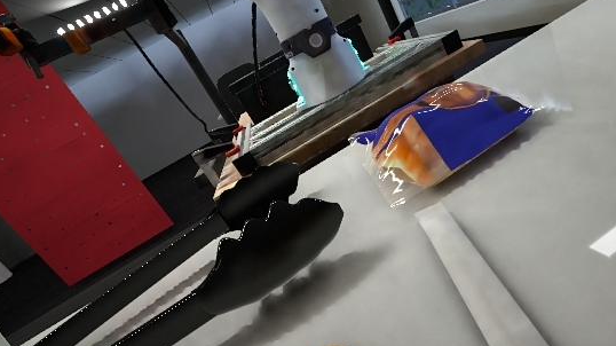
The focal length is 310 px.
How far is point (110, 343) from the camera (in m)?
0.205
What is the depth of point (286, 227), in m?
0.154
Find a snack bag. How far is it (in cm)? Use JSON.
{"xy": [417, 163], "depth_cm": 18.7}
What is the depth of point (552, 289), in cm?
10.3
